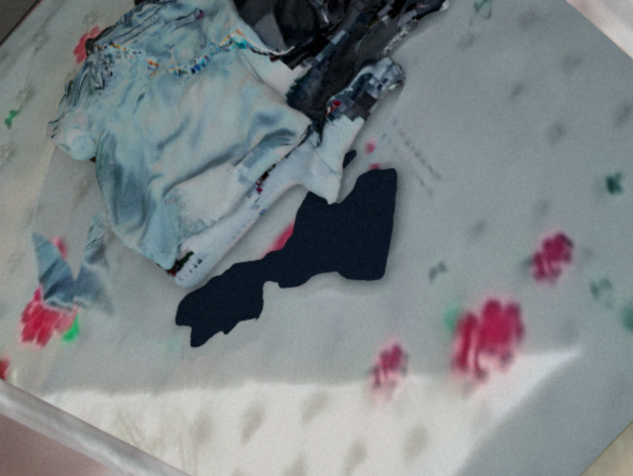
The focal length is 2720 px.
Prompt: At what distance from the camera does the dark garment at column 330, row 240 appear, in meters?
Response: 4.00

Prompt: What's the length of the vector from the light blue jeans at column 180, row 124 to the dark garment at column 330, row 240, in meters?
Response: 0.35

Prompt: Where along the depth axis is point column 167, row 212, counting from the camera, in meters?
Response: 4.15

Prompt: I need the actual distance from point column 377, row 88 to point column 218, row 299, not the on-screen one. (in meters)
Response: 0.40

